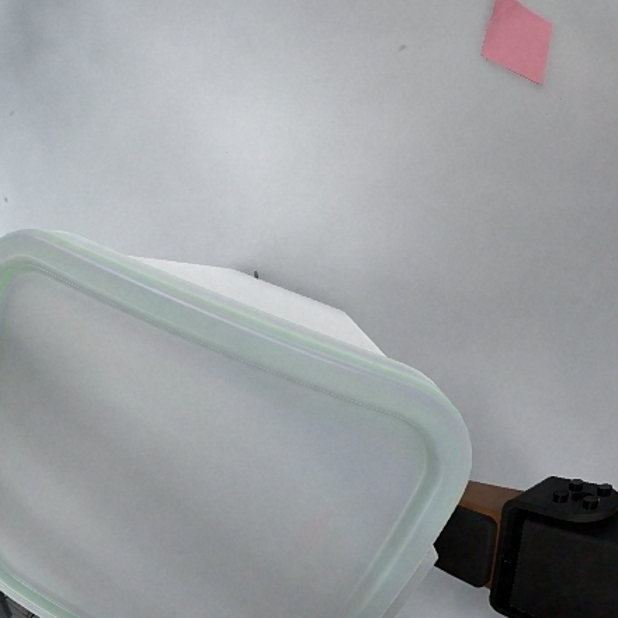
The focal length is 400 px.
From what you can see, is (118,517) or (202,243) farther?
(202,243)

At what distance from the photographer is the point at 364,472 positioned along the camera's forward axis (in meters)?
0.064

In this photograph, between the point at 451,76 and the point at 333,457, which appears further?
the point at 451,76

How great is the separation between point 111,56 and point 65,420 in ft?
0.894

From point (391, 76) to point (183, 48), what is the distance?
0.141m

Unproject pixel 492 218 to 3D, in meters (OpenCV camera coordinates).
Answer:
(0.115, -0.055, 0.230)

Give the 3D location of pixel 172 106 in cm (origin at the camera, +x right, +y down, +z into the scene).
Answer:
(-8.9, -13.0, 22.8)

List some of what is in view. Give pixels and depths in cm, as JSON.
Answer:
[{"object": "pink card", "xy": [506, 33], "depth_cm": 21.3}]

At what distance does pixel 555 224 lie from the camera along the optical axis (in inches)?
9.01

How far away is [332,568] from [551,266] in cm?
23.9

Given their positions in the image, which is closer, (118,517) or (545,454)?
(118,517)

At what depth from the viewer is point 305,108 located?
226 mm

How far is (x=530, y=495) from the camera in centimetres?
8.2

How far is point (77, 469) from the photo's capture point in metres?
0.066

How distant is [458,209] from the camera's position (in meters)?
0.230

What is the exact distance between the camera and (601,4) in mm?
205

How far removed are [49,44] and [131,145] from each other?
0.438 feet

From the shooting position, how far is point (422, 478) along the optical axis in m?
0.063
